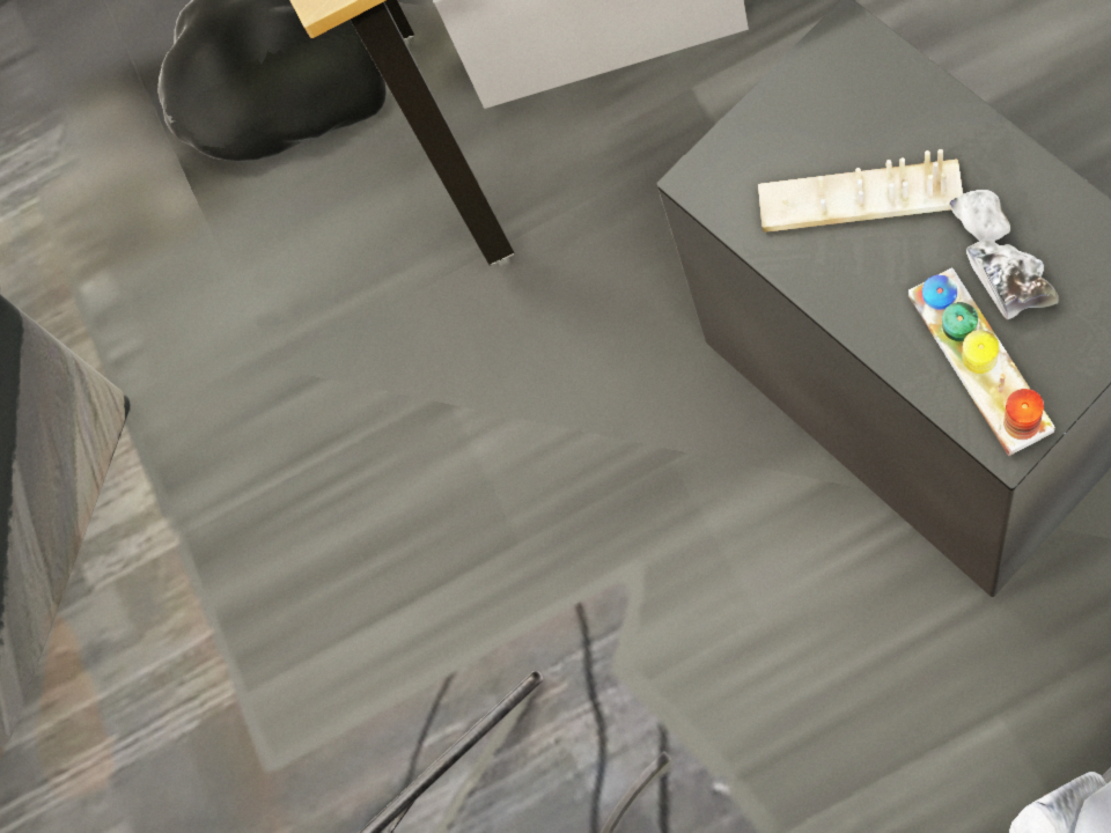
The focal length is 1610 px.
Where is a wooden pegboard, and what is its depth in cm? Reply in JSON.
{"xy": [926, 194], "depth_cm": 172.2}
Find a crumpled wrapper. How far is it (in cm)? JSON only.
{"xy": [991, 223], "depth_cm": 167.5}
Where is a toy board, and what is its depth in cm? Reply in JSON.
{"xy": [1002, 380], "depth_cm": 160.0}
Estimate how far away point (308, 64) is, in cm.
237.1
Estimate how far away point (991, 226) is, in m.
1.675
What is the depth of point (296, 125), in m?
2.377
